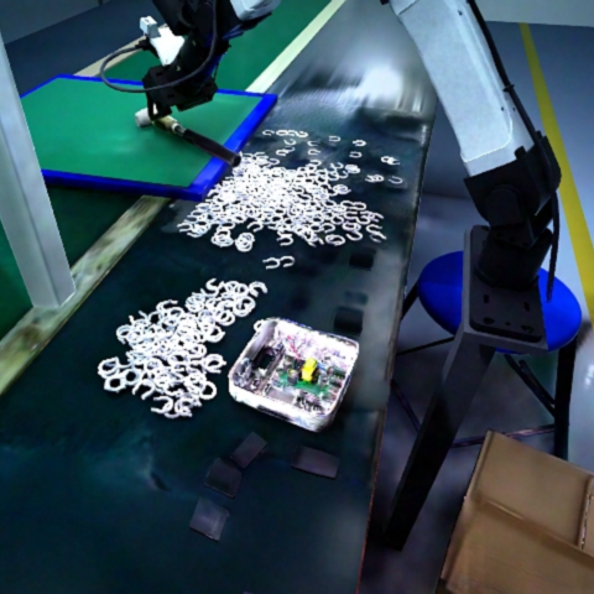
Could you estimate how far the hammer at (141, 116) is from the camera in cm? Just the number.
89.7
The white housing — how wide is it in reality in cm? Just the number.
10.2
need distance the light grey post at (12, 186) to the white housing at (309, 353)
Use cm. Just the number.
32.9
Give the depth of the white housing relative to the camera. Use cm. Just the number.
51.1
